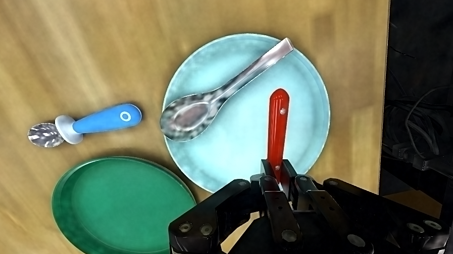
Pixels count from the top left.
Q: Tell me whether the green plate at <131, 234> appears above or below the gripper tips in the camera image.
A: Below.
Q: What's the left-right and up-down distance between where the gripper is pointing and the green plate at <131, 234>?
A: Left 19.5 cm, down 13.6 cm.
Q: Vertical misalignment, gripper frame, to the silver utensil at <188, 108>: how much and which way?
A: Up 5.1 cm.
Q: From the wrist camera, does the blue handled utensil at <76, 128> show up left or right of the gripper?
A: Left.
